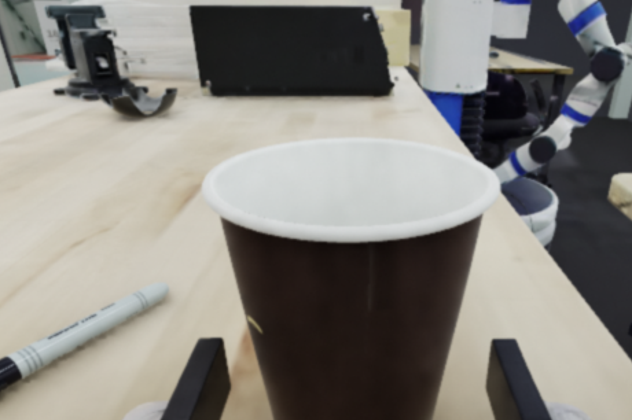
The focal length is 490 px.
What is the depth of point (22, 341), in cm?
25.1
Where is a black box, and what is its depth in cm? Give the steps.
Pixel: (296, 45)
Edges: (195, 51), (387, 51)
Size in pixels = 387 - 195 = 192 px
True size ≈ 33.2 cm
Depth = focal length · true size / size in pixels = 490 · 33.2 / 192 = 84.7 cm
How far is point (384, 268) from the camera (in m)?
0.12
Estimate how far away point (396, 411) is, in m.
0.15
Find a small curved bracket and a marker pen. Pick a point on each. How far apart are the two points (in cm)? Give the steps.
Small curved bracket: at (129, 103), depth ≈ 69.3 cm
Marker pen: at (29, 356), depth ≈ 22.4 cm
Offset across the image ≈ 32.0 cm
Depth offset = 69.3 - 22.4 = 46.9 cm
Total distance = √(offset across the image² + depth offset²) = √(32.0² + 46.9²) = 56.8 cm
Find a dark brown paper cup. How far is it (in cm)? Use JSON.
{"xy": [355, 221], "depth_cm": 20.0}
